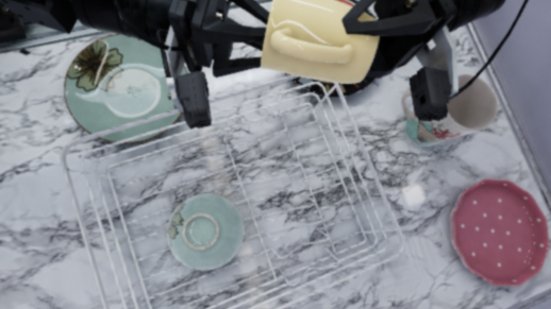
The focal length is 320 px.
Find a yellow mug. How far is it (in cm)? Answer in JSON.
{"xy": [287, 46], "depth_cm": 25.6}
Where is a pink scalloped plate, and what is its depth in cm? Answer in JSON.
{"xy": [494, 242], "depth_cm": 60.4}
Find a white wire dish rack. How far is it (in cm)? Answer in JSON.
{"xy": [106, 307], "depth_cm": 39.4}
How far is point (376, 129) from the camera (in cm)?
61.9
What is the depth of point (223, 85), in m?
0.592
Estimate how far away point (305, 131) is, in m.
0.598
